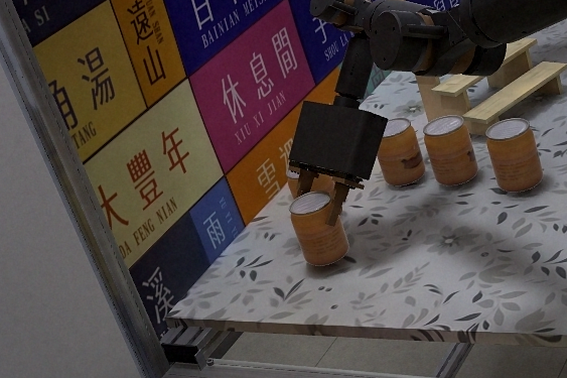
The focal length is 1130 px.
Input: More than 0.1 m wide: is that true of the cylindrical container at [514, 165]? (yes/no)
Output: no
Input: What's the depth to the cylindrical container at [514, 165]?
Output: approximately 1.56 m
Input: Please, the length of the cylindrical container at [514, 165]?
Output: approximately 0.10 m
